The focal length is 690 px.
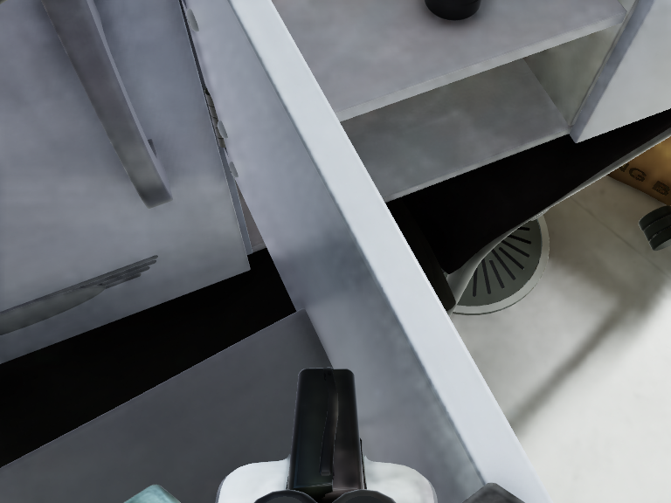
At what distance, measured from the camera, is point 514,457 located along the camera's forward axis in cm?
11.5

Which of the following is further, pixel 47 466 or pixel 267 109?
pixel 47 466

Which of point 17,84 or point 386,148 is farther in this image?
point 386,148

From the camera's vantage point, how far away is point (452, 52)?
377 mm

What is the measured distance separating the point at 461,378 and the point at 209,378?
16.6 cm

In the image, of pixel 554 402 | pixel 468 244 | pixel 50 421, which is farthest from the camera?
pixel 554 402

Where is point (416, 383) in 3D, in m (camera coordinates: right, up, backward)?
(0.015, -0.025, -0.131)

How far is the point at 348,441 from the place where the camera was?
119 millimetres

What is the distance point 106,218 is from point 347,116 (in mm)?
134

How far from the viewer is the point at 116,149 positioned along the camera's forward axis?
0.249 m

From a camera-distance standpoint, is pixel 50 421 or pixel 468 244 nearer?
pixel 50 421

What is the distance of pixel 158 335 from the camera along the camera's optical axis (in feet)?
1.558

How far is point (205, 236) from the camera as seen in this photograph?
0.386 metres

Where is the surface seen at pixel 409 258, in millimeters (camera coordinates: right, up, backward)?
(14, -1, -130)

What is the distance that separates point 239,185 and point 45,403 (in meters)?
0.232

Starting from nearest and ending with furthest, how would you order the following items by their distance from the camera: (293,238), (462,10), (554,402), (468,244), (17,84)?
(293,238)
(17,84)
(462,10)
(468,244)
(554,402)

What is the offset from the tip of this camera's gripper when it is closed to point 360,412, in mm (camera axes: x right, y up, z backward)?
(10, -24, -94)

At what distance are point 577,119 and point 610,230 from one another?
604mm

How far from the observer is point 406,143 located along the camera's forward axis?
0.480m

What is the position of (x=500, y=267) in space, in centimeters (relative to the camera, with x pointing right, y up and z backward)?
(23.8, -2.3, -99.6)

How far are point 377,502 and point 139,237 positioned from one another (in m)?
0.282

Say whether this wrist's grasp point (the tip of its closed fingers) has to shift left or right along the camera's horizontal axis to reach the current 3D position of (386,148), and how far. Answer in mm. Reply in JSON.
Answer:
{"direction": "right", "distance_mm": 37}

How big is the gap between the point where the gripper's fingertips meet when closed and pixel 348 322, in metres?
0.039

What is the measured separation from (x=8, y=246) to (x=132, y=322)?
0.169 m

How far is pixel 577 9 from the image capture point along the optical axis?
0.390 meters

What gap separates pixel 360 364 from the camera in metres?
0.192

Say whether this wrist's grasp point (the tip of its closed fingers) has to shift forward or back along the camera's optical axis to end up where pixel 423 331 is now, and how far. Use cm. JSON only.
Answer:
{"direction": "back", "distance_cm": 2.2}
